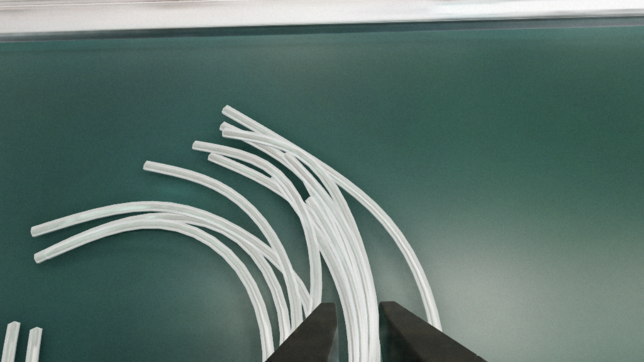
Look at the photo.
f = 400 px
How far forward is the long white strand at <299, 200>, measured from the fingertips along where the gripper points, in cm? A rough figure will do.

8

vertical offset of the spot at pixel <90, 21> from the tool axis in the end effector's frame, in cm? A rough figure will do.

up 10

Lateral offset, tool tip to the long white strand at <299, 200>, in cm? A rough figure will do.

left 2

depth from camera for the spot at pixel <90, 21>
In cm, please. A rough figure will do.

23

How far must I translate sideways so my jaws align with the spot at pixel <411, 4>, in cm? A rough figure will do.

right 4

